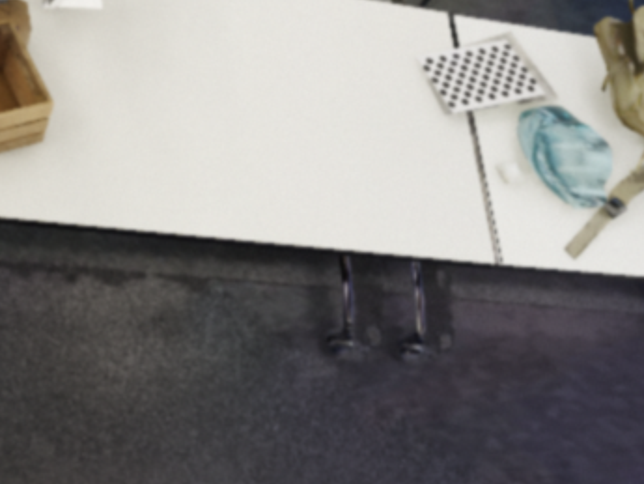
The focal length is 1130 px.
Question: which one is more distant the spot at column 447, row 333 or the spot at column 460, row 124
Reply in plain English.
Answer: The more distant is the spot at column 447, row 333.

Question: which one is more distant the spot at column 120, row 430 or the spot at column 286, row 258
Reply in plain English.
Answer: The more distant is the spot at column 286, row 258.

Question: which one is more distant the spot at column 249, row 402 or the spot at column 126, row 32
Reply in plain English.
Answer: The more distant is the spot at column 249, row 402.

